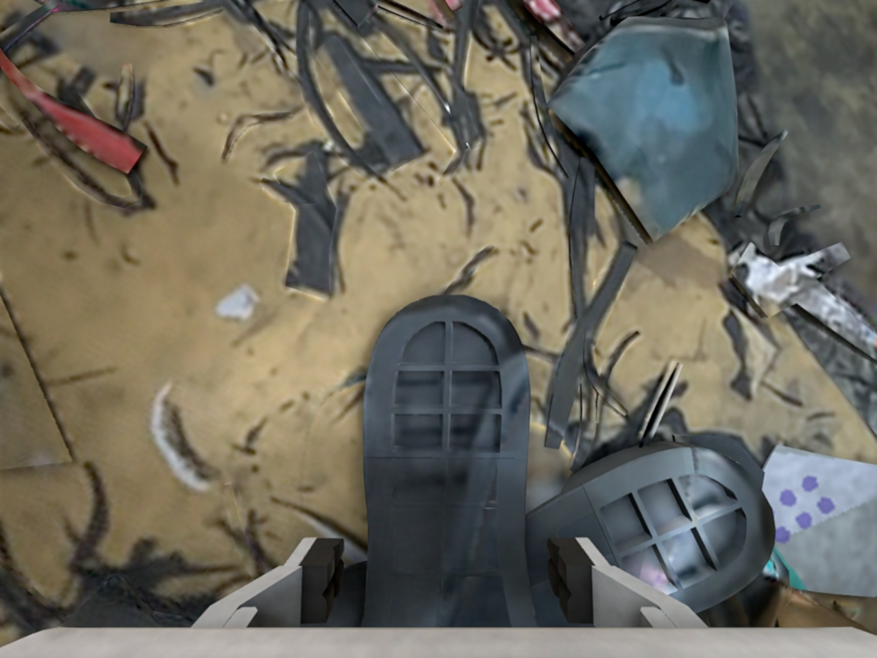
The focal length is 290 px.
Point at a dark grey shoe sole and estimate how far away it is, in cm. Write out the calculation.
Position in the image: (453, 542)
Opposite edges: (363, 461), (527, 461)
Size in the image = 527 - 363 = 164 px
Real size ≈ 7.0 cm
Depth = focal length * real size / size in the image = 290 * 7.0 / 164 = 12.4 cm
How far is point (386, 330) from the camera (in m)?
0.126
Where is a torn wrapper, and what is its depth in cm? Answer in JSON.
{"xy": [768, 296], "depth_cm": 15.1}
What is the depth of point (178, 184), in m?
0.138
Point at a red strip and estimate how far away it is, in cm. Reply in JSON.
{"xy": [122, 150], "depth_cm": 13.4}
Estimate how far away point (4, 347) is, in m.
0.131
